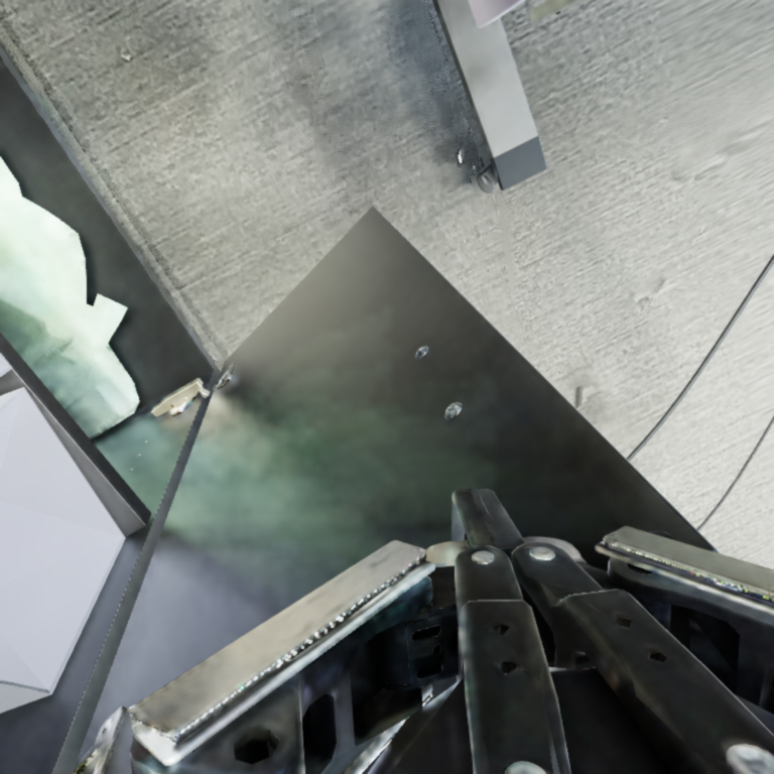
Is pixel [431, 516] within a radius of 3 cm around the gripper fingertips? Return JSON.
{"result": false}
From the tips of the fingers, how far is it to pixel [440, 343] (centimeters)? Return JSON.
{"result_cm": 16.0}
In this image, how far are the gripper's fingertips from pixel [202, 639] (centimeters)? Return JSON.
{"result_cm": 19.1}
